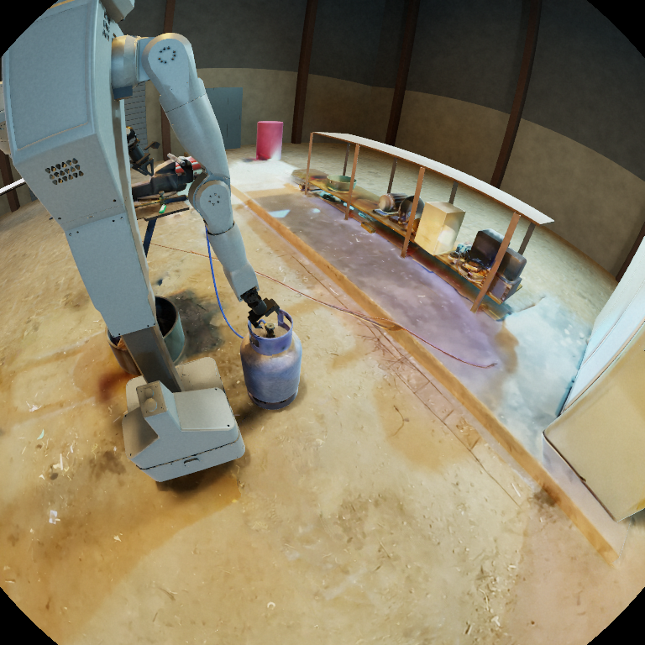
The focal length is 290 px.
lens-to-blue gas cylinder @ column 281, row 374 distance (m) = 1.29
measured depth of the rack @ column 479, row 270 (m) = 2.18
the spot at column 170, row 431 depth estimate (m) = 0.84
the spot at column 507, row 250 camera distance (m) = 1.90
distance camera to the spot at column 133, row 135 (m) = 0.77
